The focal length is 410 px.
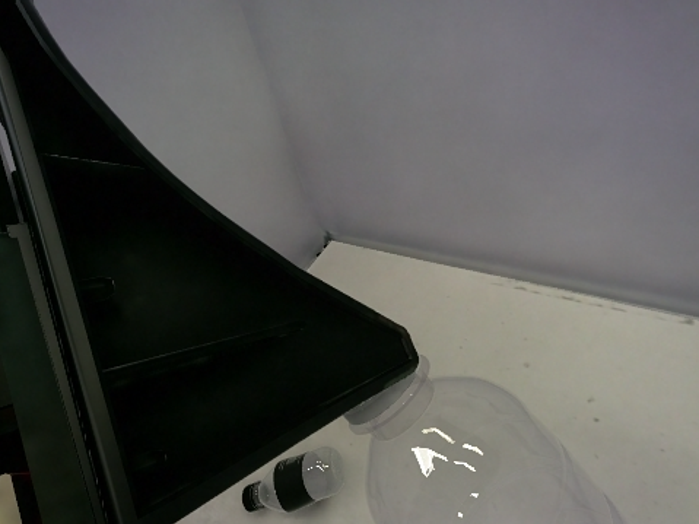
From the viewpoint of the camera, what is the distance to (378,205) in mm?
800

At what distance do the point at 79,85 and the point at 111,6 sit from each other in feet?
1.901

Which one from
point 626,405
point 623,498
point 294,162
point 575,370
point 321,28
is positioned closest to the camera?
point 623,498

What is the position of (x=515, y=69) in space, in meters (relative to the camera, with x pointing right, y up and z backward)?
(0.210, 0.242, -0.508)

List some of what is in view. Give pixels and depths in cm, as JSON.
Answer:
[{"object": "clear plastic bottle", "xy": [301, 488], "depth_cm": 49.6}]

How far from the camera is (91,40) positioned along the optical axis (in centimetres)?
50.8

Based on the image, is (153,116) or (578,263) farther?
(578,263)

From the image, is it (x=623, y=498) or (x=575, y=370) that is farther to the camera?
(x=575, y=370)

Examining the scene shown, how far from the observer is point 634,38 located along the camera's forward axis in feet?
1.400

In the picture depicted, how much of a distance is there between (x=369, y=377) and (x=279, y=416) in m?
0.027

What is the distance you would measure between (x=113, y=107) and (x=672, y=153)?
27.69 inches

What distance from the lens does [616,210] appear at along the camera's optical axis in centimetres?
55.9

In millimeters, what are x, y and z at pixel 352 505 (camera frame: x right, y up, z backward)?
(4, -314, -523)

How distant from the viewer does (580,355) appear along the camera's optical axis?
0.589 meters

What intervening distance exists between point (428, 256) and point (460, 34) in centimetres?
41.7

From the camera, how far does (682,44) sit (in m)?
0.409

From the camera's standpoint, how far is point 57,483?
0.178 feet

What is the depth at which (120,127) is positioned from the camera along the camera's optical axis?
82 millimetres
